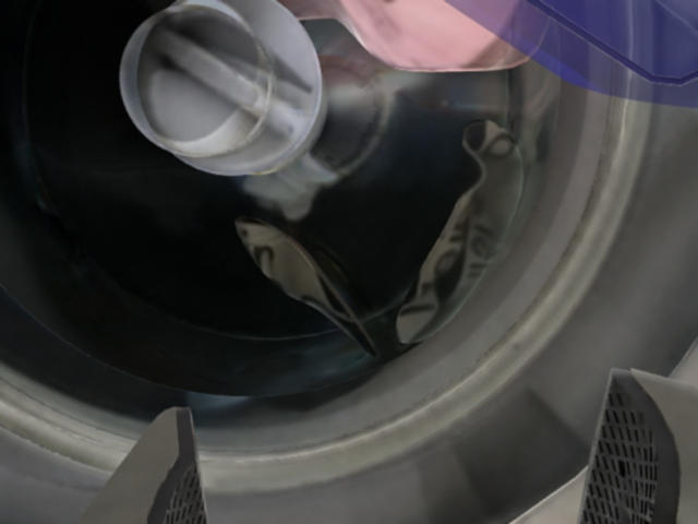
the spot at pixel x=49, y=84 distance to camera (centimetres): 55
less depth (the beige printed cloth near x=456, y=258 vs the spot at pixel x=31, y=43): beige printed cloth near x=456, y=258
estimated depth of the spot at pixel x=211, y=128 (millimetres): 330
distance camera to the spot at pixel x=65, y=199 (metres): 0.57
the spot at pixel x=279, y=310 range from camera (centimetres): 60
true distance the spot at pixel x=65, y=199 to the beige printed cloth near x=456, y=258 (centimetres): 32
